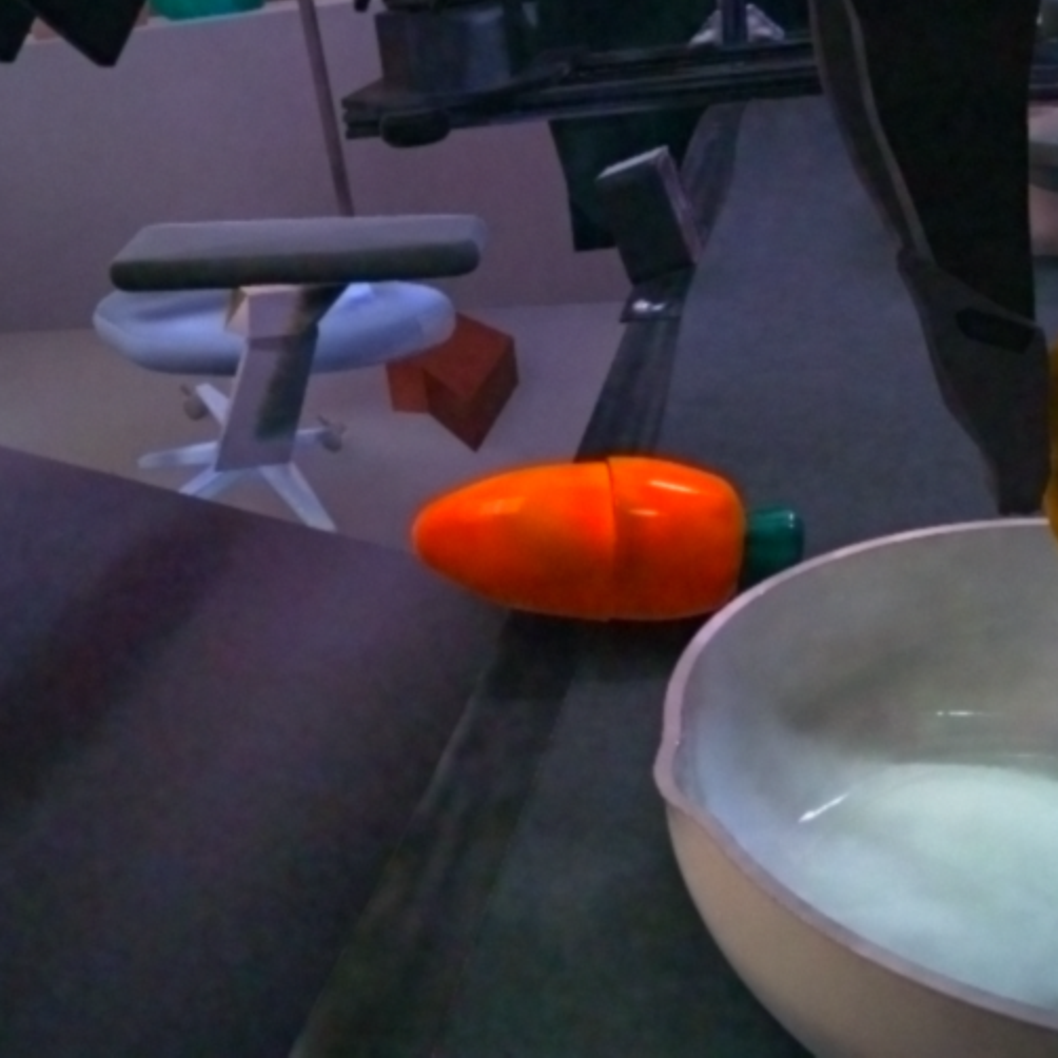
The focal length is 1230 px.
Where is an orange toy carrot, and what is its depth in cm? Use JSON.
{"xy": [662, 519], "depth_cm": 25.9}
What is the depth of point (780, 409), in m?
0.373
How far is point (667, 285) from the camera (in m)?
0.500
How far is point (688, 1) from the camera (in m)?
1.037
